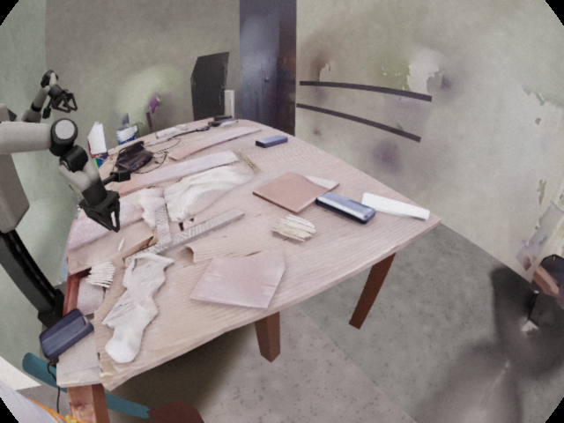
The distance from the dark blue power bank located at (63, 330) to the pale pink board located at (245, 271) is 41.9 centimeters.
The actual distance between the spot at pixel (281, 248) and the white slab located at (374, 200) is close to 30.9 centimeters.
The pale pink board located at (245, 271) sits 43.3 centimeters from the camera.
Relative to the camera, the white slab located at (374, 200) sits at a depth of 61.0 centimeters.
Of the two, the long pinkish board located at (186, 165) and the dark blue power bank located at (63, 330), the farther is the long pinkish board.
Looking through the camera, the white wavy strip located at (148, 270) is about 43.2 centimeters away.
Of the spot at pixel (90, 352) and the spot at pixel (171, 224), the shallower in depth is the spot at pixel (90, 352).
Measured point to point, the long pinkish board located at (186, 165) and the spot at pixel (211, 291) are 57.1 centimeters apart.
